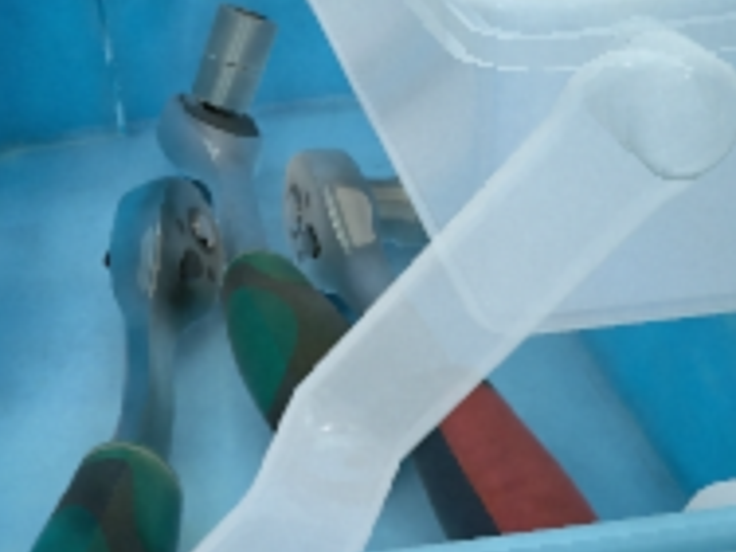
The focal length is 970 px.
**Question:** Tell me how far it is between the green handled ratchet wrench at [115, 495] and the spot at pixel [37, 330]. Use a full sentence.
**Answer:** As the crow flies, the green handled ratchet wrench at [115, 495] to the spot at pixel [37, 330] is 9.0 cm.

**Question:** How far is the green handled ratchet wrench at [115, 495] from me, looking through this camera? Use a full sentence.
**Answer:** Relative to the camera, the green handled ratchet wrench at [115, 495] sits at a depth of 13.0 cm.

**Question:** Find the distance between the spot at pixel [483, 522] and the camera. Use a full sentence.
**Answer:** The photo places the spot at pixel [483, 522] at a depth of 13.2 cm.

